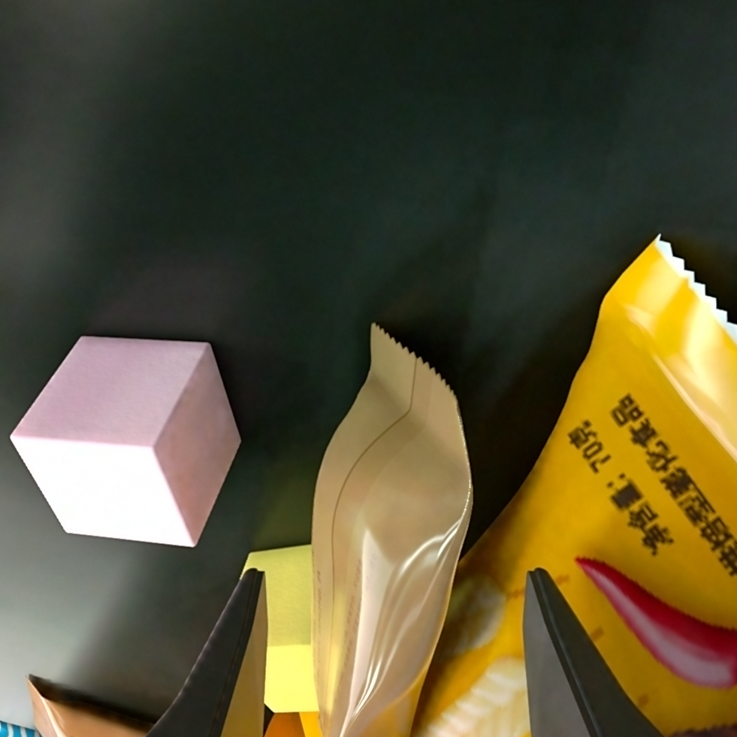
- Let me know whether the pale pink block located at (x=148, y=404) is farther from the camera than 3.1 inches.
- yep
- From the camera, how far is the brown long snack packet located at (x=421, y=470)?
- 5.9 inches
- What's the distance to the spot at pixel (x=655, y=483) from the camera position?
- 5.8 inches
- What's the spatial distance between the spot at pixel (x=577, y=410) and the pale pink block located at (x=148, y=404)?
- 3.6 inches
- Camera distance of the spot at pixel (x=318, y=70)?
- 5.6 inches
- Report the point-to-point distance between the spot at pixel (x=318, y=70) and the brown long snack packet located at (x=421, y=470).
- 2.9 inches
